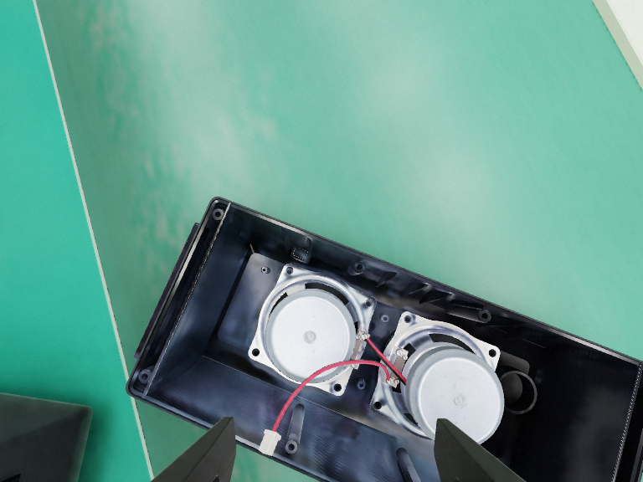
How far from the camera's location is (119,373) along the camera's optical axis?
7.60 inches

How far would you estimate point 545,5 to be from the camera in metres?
0.226

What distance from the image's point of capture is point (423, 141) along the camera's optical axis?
8.37 inches

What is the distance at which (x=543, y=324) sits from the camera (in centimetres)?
13.1

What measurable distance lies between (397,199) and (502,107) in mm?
104

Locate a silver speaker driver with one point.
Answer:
(313, 324)

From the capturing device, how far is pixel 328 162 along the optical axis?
8.33 inches

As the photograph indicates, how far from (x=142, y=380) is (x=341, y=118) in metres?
0.198

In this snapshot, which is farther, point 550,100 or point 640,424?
point 550,100

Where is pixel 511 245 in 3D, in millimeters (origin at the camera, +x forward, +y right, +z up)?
(201, 129, -3)

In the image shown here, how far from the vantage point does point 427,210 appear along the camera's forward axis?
206 millimetres

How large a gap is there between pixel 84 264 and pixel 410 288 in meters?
0.216

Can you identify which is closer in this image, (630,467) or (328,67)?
(630,467)

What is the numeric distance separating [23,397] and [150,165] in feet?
0.525

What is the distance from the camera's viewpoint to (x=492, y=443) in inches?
7.09

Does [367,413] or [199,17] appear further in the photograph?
[199,17]

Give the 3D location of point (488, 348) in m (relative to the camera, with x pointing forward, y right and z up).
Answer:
(0.178, 0.100, -0.064)

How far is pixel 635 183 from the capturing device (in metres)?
0.206
